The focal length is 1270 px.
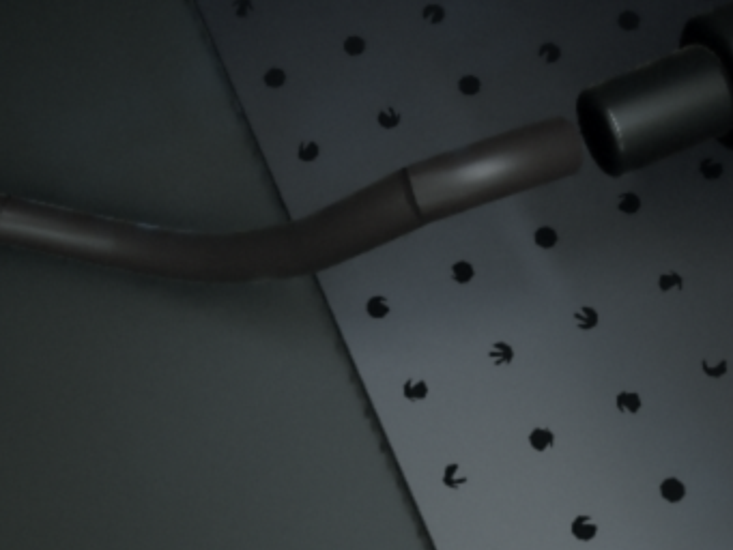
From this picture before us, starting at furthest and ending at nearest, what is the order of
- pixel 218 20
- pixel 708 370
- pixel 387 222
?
pixel 218 20, pixel 708 370, pixel 387 222

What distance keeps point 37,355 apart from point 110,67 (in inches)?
3.64

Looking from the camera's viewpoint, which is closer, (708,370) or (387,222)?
(387,222)

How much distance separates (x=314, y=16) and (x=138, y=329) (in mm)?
107

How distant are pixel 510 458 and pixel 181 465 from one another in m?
0.09

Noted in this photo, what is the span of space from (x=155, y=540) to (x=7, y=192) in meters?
0.11

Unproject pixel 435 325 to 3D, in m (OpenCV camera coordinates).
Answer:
(0.019, 0.014, 0.349)

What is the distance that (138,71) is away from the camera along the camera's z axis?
1.269 ft

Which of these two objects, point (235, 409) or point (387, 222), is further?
point (235, 409)

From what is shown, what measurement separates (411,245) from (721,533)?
0.366ft

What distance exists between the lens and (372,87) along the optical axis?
1.215 feet

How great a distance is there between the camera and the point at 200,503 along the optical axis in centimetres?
34.7

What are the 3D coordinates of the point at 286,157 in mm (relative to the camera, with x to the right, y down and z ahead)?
(-23, -34, 364)

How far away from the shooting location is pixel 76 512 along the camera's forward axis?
0.35 meters

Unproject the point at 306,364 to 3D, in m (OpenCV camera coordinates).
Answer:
(-0.017, 0.025, 0.359)

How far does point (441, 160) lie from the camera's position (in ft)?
0.92

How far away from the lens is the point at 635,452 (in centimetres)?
33.8

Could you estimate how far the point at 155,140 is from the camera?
38.0cm

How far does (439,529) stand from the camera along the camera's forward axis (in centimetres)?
33.2

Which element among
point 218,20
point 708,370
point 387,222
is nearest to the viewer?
point 387,222

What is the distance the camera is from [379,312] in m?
0.35

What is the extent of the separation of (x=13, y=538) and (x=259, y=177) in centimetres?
12.5

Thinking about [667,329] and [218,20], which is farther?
[218,20]
